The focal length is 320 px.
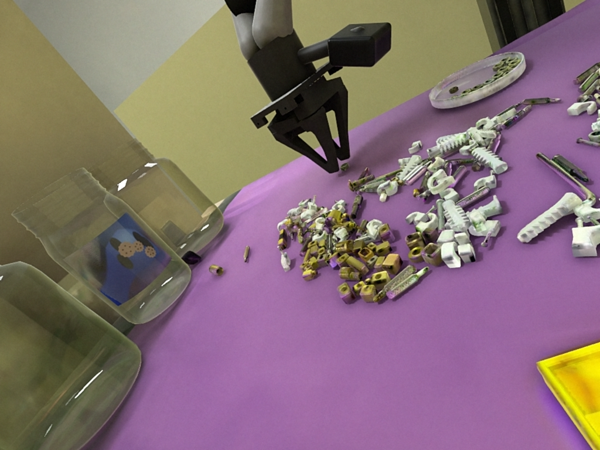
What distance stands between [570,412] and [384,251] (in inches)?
4.84

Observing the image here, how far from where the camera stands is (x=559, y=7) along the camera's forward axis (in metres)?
0.529

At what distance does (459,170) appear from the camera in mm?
225

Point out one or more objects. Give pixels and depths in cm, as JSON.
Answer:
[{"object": "clear jar", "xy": [137, 285], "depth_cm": 32.1}, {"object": "clear round plastic container", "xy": [439, 93], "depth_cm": 37.4}, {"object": "white wall plug", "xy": [443, 145], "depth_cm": 25.8}]

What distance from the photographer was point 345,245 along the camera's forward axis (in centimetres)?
22.3

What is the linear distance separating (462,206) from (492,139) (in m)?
0.075

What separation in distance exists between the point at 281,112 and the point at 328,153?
72 millimetres

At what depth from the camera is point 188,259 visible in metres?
0.403

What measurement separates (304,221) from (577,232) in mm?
209

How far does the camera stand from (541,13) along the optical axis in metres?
0.550

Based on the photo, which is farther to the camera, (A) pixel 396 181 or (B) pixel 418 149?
(B) pixel 418 149

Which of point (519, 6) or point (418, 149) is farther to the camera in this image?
point (519, 6)

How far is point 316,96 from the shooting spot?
308 mm

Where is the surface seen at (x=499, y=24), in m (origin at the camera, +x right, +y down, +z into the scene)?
(0.362, -0.364, 0.572)

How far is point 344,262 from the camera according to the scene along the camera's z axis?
21.9 cm

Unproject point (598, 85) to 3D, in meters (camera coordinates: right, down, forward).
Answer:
(0.206, -0.097, 0.218)

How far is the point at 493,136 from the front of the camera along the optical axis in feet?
0.752
